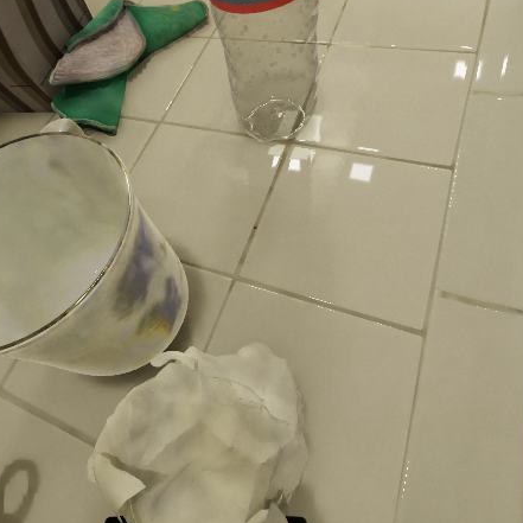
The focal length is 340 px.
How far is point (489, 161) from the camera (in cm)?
21.3
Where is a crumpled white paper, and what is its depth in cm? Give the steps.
Location: (215, 486)
Edge pixels: (86, 467), (305, 467)
Apparent span = 305 - 86 = 219 px
True span ~ 6.4 cm
Depth = focal length * true span / apparent span = 340 * 6.4 / 219 = 9.9 cm
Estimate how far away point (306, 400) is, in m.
0.17
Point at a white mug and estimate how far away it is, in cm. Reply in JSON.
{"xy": [50, 242], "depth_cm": 18.6}
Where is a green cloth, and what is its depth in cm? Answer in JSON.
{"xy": [82, 99], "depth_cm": 29.5}
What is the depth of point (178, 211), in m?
0.24
